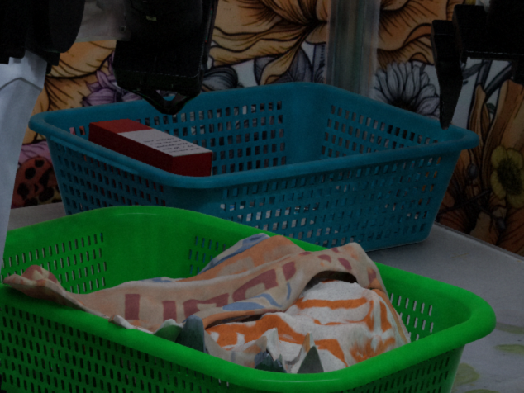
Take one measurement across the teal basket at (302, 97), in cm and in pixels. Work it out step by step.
Actual size ≈ 38.4 cm
Edge pixels: (29, 128), (449, 181)
Size in the image = √((449 - 29)² + (181 - 128)²) = 423 px
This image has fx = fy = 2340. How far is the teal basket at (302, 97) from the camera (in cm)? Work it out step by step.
Distance = focal length · actual size / size in the image = 2340 · 38.4 / 423 = 212.4 cm
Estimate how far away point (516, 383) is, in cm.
181.9
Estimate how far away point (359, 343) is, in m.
1.644
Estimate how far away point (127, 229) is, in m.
1.873
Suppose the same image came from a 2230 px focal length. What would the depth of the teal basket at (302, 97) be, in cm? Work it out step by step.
Distance = focal length · actual size / size in the image = 2230 · 38.4 / 423 = 202.4 cm
